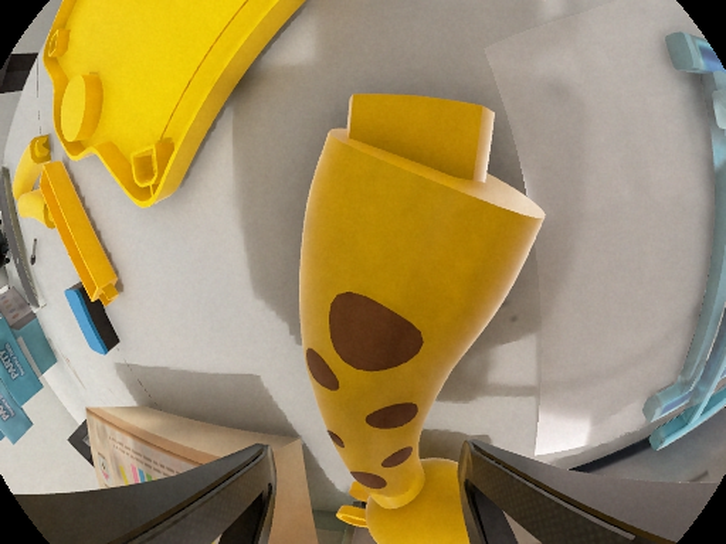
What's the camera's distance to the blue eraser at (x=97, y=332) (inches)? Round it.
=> 5 in
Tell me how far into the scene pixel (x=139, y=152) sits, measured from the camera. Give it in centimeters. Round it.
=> 7 cm
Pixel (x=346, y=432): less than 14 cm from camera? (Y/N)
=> Y
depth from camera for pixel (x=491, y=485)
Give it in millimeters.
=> 43 mm
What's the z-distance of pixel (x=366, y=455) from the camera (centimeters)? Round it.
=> 7 cm
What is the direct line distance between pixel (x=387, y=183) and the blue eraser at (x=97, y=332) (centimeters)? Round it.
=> 21 cm
